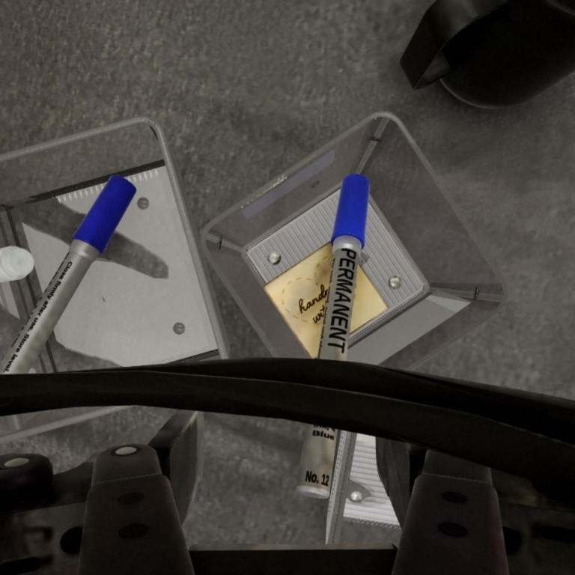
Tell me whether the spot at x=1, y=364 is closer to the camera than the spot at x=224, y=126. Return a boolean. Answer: True
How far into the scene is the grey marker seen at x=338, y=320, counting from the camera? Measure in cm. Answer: 20.6 centimetres.
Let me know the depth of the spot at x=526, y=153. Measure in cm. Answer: 27.5 centimetres.
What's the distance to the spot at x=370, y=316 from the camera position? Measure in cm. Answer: 24.8 centimetres.
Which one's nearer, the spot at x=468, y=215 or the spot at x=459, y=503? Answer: The spot at x=459, y=503.
